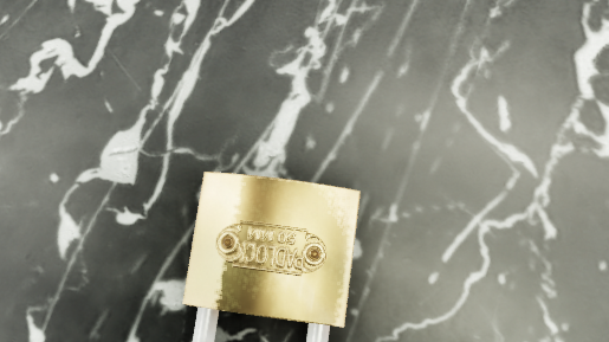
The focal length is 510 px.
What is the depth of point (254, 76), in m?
0.168
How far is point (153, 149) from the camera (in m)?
0.166
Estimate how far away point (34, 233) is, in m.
0.165
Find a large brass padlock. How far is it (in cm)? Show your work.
Position in the image: (250, 246)
Edges: (183, 297), (345, 317)
Apparent size = sqrt((345 - 183)^2 + (317 - 297)^2) = 163 px
Real size ≈ 4.6 cm
Distance = focal length * real size / apparent size = 510 * 4.6 / 163 = 14.4 cm
